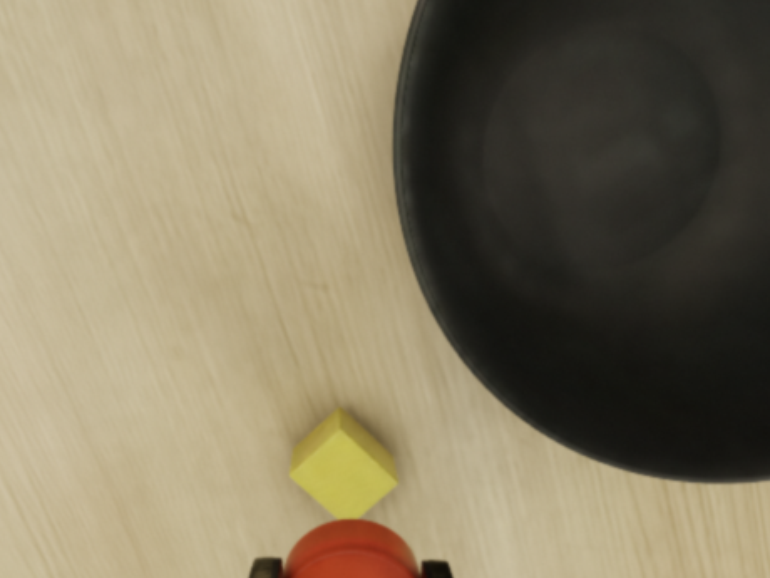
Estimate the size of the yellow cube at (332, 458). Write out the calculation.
Actual size: about 3.6 cm
Opposite edges: (308, 434), (377, 502)
Apparent size = sqrt((377 - 308)^2 + (502 - 434)^2) = 97 px
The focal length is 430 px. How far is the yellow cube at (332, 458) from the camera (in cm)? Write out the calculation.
Distance from the camera = focal length * actual size / apparent size = 430 * 3.6 / 97 = 16.0 cm
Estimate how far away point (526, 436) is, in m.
0.180
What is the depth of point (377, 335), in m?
0.172
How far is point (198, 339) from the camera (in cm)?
17.2
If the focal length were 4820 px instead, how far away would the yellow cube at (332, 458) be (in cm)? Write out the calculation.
Distance from the camera = focal length * actual size / apparent size = 4820 * 3.6 / 97 = 178.9 cm
